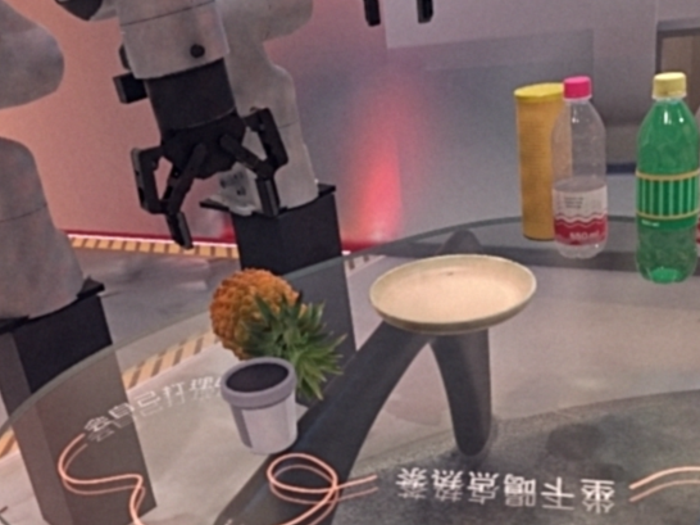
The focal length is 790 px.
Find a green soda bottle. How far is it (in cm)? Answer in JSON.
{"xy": [660, 245], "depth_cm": 88.5}
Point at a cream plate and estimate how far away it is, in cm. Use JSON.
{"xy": [459, 284], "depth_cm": 99.1}
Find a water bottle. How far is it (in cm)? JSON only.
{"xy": [571, 211], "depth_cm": 98.4}
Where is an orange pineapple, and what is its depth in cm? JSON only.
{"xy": [262, 325], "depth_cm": 79.5}
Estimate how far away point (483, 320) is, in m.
0.852
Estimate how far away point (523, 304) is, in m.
0.873
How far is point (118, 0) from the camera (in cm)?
67.0
